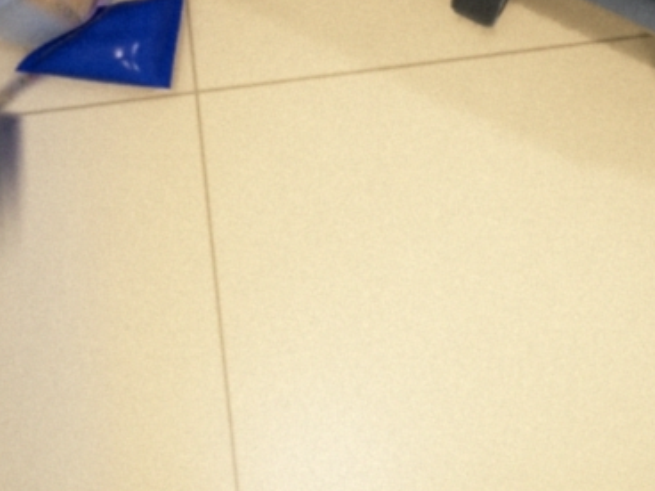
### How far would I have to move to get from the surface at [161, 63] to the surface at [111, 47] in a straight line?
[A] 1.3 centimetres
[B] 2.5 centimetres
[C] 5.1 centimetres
[C] 5.1 centimetres

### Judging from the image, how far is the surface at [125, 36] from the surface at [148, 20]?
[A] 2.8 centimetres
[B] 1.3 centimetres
[A] 2.8 centimetres

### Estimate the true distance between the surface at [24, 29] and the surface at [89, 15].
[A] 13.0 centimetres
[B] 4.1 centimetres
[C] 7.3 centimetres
[C] 7.3 centimetres

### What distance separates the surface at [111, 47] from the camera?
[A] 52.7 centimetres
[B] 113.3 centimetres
[B] 113.3 centimetres

